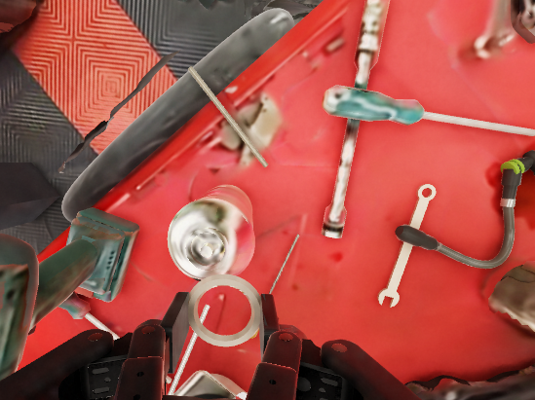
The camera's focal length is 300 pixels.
Query: How far sideways must you move the gripper to be aligned with the silver can at (212, 217)?
Result: Left 12 mm.
Query: How far sideways must you move the gripper to be aligned with the silver long socket bar at (373, 0)?
(a) left 131 mm
(b) right 131 mm
Result: (b) right 131 mm
Query: My hand camera: how far up or down to the silver can at (212, 217) from my aim?
(a) up 40 mm
(b) down 40 mm
Result: (a) up 40 mm
Query: In the picture from the camera on the wrist, what's the up/down difference between the silver long socket bar at (373, 0) and the gripper's direction line?
(a) up 231 mm
(b) down 231 mm
Result: (a) up 231 mm
